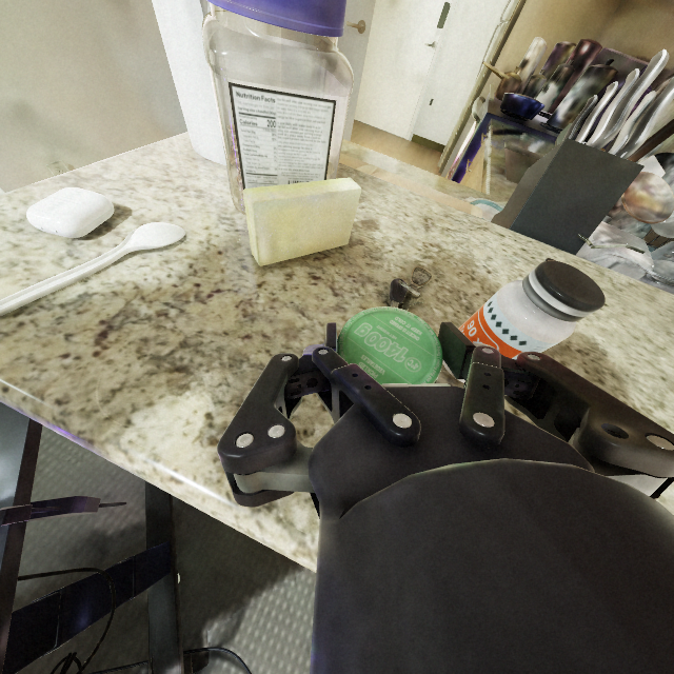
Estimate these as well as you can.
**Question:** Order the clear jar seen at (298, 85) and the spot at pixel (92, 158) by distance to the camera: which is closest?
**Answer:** The clear jar seen at (298, 85).

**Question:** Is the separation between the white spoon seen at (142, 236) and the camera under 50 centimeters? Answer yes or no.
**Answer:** Yes.

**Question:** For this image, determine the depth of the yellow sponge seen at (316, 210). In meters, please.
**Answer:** 0.230 meters.

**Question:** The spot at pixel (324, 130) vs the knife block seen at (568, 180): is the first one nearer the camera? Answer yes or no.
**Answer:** Yes.

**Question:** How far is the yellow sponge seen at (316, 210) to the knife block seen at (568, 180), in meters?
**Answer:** 0.466 meters.

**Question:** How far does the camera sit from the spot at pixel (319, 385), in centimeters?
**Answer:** 12.3 centimeters.

